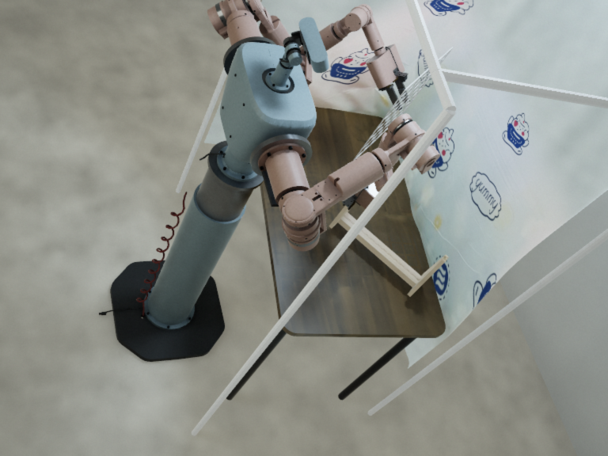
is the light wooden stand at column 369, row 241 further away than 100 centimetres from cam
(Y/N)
Y
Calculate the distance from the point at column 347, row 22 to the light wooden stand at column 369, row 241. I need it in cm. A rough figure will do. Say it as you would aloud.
Seventy-three centimetres
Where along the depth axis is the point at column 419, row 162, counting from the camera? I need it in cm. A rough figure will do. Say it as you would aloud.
One hundred sixty-nine centimetres
